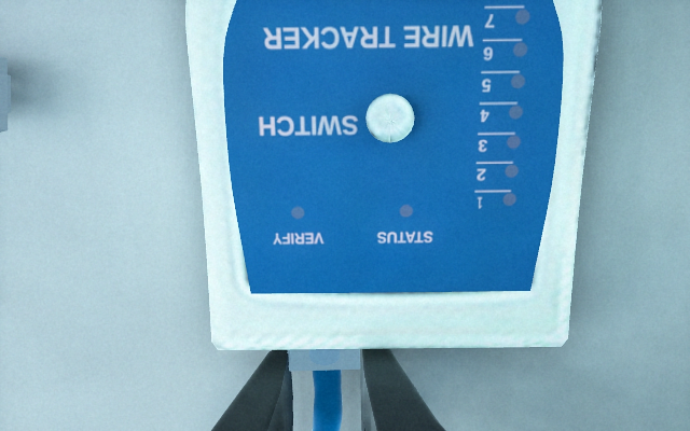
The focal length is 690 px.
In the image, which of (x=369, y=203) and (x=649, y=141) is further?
(x=649, y=141)

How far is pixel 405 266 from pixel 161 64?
0.177 ft

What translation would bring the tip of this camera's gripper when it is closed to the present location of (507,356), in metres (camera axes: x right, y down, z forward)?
(0.035, 0.001, 0.016)

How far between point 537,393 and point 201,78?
0.298 ft

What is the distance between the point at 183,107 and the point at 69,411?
6.7cm

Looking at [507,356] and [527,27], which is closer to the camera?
[527,27]

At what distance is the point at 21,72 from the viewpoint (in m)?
0.115

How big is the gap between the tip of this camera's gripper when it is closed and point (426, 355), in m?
0.024

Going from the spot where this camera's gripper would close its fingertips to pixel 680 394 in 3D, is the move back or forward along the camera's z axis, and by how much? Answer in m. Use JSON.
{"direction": "forward", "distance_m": 0.018}

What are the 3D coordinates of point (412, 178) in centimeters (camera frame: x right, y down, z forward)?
(0.9, -0.5, 9.2)

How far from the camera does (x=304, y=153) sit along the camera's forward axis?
0.090 metres

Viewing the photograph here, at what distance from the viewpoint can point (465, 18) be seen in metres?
0.085

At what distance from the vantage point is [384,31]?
0.085 metres

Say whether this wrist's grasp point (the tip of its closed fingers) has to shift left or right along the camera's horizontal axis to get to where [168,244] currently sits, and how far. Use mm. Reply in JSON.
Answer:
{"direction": "left", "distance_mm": 29}

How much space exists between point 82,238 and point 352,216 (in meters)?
0.058

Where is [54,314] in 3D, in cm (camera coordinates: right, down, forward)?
(-5.5, 1.9, 13.0)

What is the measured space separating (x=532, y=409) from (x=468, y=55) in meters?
0.080

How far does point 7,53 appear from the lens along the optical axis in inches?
4.47

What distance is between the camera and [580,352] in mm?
132

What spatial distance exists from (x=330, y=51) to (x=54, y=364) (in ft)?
0.287

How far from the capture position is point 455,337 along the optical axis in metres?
0.100

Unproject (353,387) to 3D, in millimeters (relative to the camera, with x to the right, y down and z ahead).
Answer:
(2, 34, 135)

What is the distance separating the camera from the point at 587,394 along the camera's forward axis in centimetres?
13.5

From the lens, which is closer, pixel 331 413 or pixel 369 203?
pixel 369 203

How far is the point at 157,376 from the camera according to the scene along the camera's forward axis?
0.134 m
